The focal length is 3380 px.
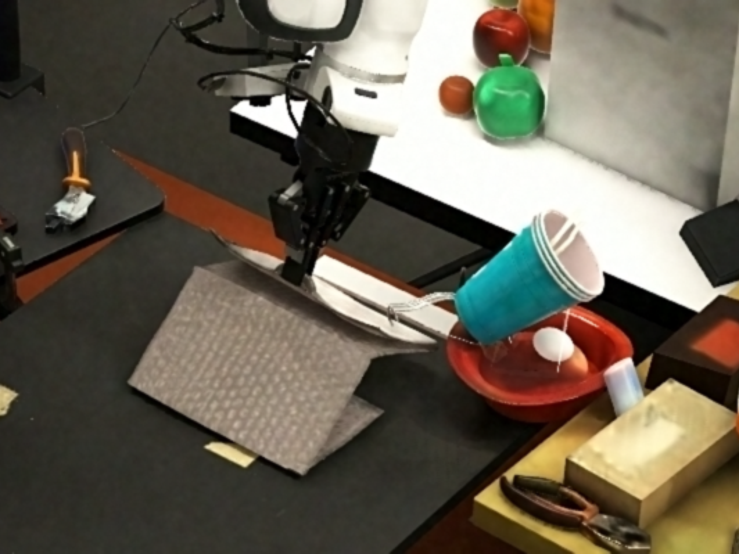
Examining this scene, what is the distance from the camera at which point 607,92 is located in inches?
143.04

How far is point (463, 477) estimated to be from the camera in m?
3.137

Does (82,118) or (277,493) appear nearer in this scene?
(277,493)

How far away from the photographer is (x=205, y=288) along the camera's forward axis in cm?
322.0

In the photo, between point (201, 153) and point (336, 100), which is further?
point (201, 153)

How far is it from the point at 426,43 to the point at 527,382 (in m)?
0.774

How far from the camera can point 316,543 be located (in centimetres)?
305.7

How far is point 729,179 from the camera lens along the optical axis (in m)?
3.611

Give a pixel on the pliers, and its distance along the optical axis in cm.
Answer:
(601, 532), 302.8 cm

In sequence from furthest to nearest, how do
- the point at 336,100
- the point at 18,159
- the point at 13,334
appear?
the point at 18,159 > the point at 13,334 > the point at 336,100

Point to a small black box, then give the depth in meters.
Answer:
[731, 243], 3.563 meters

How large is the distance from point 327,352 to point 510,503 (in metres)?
0.230

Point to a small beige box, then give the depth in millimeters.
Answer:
[638,471], 3048 millimeters

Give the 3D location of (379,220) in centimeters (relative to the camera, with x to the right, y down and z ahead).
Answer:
(1.4, -7.8, 471.2)

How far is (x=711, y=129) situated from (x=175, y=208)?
3.927ft

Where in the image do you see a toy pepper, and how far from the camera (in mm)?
(497,104), 3691 mm

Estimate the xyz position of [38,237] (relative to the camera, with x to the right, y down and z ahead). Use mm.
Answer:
(-333, -40, 3395)

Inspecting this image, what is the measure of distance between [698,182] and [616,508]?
0.655 meters

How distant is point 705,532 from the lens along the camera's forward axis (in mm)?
3048

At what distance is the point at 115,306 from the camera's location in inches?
131.07

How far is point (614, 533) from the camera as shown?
3.027 metres

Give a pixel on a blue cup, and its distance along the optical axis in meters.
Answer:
(569,270), 3.211 meters
